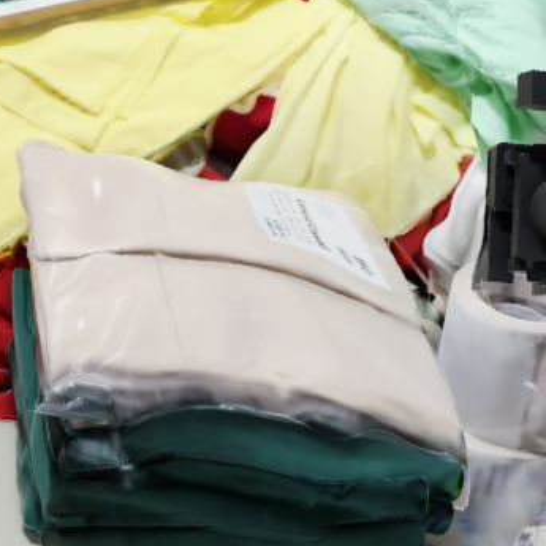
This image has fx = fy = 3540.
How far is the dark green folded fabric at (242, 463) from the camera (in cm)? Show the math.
True span ≈ 31.9 cm
Edges: (30, 454), (463, 473)
Apparent span = sqrt((463 - 30)^2 + (473 - 454)^2) = 433 px
Depth = focal length * true span / apparent span = 3540 * 31.9 / 433 = 260.8 cm
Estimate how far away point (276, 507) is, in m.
2.61
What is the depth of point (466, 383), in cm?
270.6
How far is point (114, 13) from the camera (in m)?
2.91
